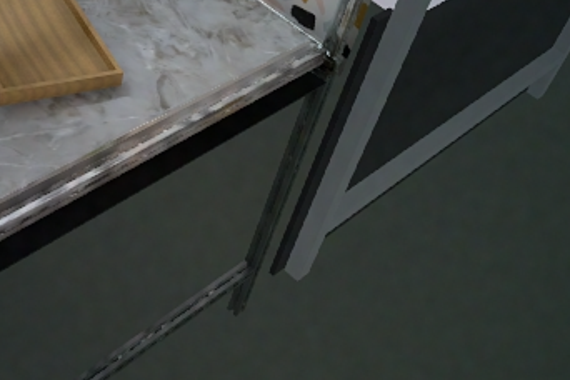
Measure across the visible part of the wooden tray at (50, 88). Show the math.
True size ~ 18.0 cm
Opposite edges: (5, 96), (123, 76)
Apparent size = sqrt((123 - 5)**2 + (96 - 76)**2) = 120 px
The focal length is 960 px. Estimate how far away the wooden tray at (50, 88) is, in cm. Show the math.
Distance from the camera = focal length * true size / apparent size = 960 * 18.0 / 120 = 144.0 cm
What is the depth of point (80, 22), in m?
1.50
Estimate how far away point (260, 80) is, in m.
1.55
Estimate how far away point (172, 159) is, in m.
1.47
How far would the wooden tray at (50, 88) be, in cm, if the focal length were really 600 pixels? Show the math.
Distance from the camera = focal length * true size / apparent size = 600 * 18.0 / 120 = 90.0 cm
